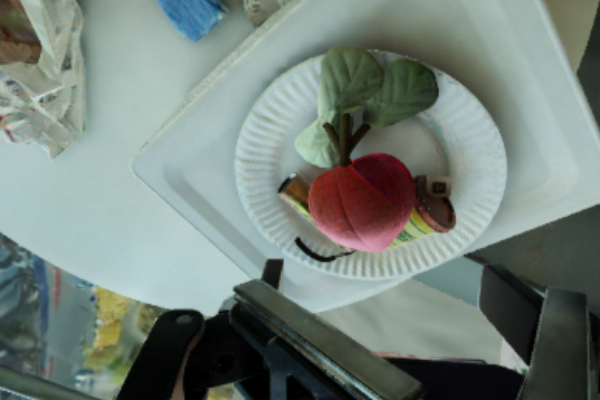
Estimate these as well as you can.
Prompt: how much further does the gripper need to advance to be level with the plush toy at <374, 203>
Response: Approximately 2.8 in.

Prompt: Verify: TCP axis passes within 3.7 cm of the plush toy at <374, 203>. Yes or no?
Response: yes

